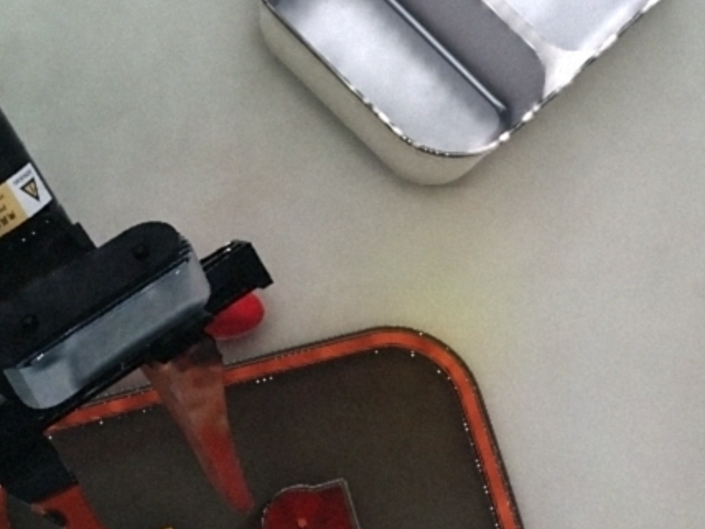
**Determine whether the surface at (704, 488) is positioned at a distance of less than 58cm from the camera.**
No.

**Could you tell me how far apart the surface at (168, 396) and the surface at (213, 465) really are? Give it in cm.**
3.3

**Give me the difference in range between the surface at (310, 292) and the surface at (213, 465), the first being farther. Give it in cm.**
12.0

